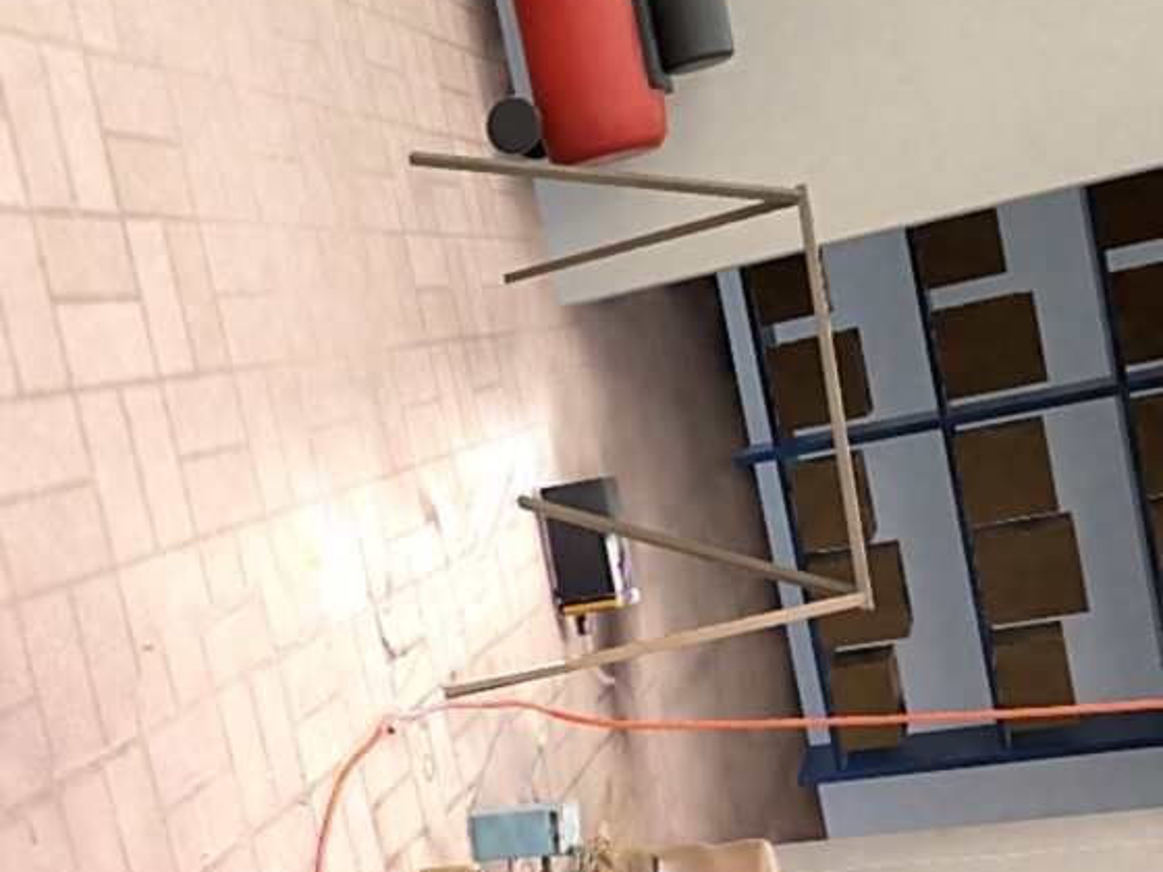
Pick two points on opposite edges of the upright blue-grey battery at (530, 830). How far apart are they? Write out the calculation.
Real size ≈ 20.7 cm
Endpoints: (471, 836), (579, 826)
Size in the image = √((579 - 471)² + (836 - 826)²) = 108 px
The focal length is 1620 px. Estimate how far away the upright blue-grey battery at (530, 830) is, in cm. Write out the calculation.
Depth = focal length × real size / size in the image = 1620 × 20.7 / 108 = 310.5 cm
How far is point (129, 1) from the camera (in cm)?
225.5
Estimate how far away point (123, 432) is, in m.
2.047
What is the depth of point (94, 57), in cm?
213.8
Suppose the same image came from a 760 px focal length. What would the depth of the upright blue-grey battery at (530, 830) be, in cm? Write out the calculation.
Depth = focal length × real size / size in the image = 760 × 20.7 / 108 = 145.7 cm
